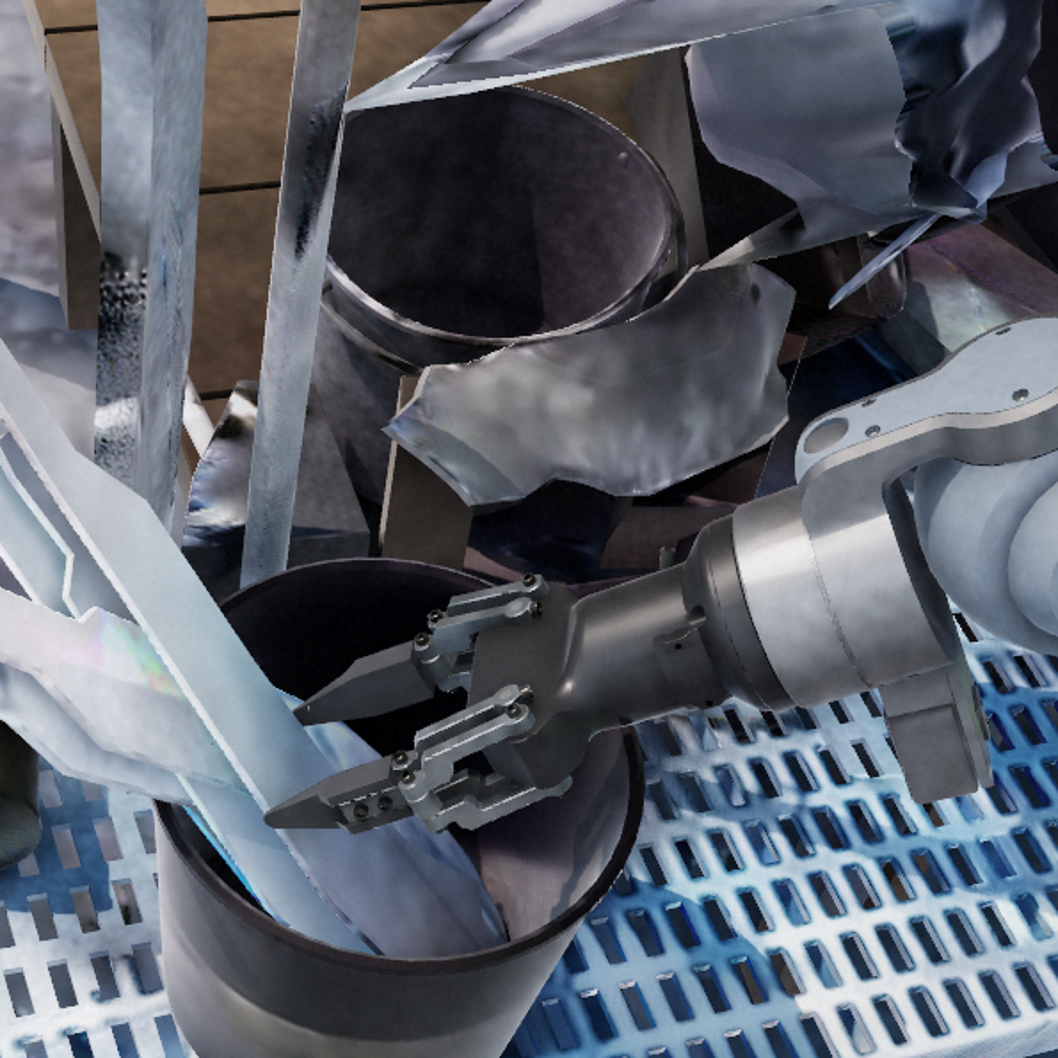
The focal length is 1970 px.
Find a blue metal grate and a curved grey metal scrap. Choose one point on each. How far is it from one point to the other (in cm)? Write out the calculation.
Blue metal grate: pixel (776, 870), depth ≈ 98.4 cm
Curved grey metal scrap: pixel (701, 374), depth ≈ 102.9 cm
Offset in the image plane ≈ 25.7 cm
Depth offset = 102.9 - 98.4 = 4.5 cm
Total distance = √(offset in the image plane² + depth offset²) = √(25.7² + 4.5²) = 26.1 cm
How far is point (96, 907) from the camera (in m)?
0.931
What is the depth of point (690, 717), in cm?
106.5
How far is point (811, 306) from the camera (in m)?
1.117
